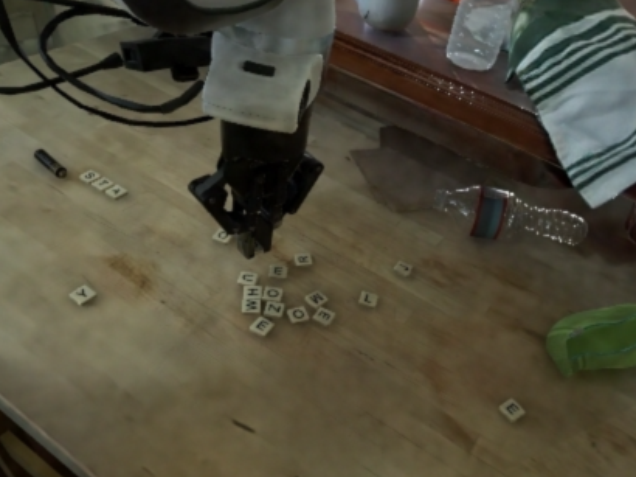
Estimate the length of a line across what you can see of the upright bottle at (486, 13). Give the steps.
Real span: about 6.1 cm
Edges: (459, 5), (508, 21)
Apparent span = sqrt((508 - 459)^2 + (21 - 5)^2) = 52 px
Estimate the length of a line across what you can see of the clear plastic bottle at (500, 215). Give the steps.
Real span: about 19.0 cm
Edges: (434, 202), (586, 232)
Apparent span = sqrt((586 - 434)^2 + (232 - 202)^2) = 155 px
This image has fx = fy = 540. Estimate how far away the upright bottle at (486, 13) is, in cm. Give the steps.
Distance from the camera = focal length * real span / apparent span = 540 * 6.1 / 52 = 63.3 cm
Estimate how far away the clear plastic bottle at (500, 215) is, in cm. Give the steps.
Distance from the camera = focal length * real span / apparent span = 540 * 19.0 / 155 = 66.2 cm
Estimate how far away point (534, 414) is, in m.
0.52
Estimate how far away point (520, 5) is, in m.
0.68
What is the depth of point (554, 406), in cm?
53.3
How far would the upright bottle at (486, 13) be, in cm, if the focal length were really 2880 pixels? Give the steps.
Distance from the camera = focal length * real span / apparent span = 2880 * 6.1 / 52 = 337.8 cm
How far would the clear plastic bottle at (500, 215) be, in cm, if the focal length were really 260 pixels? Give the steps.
Distance from the camera = focal length * real span / apparent span = 260 * 19.0 / 155 = 31.9 cm
